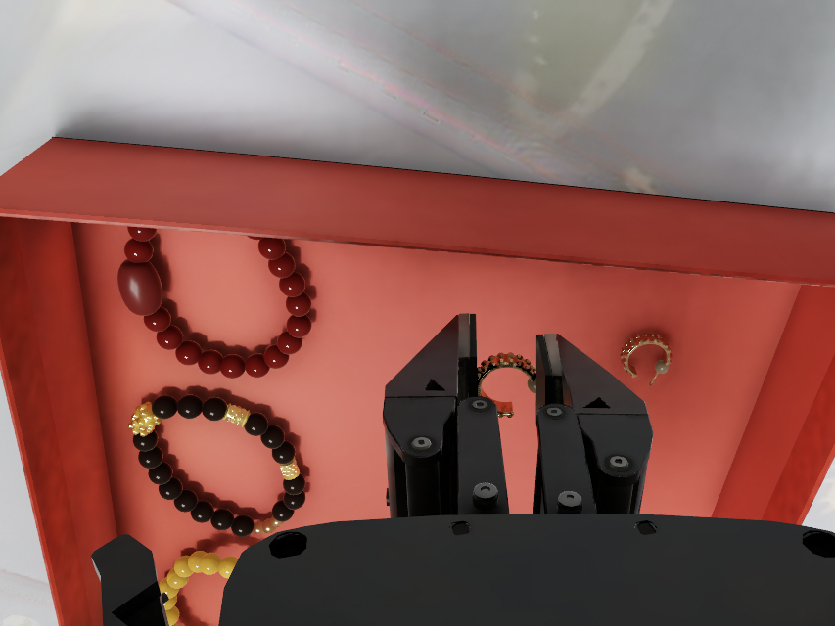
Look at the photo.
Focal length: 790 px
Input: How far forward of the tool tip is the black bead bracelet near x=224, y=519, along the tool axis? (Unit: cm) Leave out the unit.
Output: 5.8
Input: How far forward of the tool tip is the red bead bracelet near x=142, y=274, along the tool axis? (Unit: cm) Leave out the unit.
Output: 4.4
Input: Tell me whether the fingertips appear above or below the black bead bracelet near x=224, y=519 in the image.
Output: above
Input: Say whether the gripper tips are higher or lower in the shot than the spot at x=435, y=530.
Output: higher
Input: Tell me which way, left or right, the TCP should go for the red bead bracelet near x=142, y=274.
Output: left
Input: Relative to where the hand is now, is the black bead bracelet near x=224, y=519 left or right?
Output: left
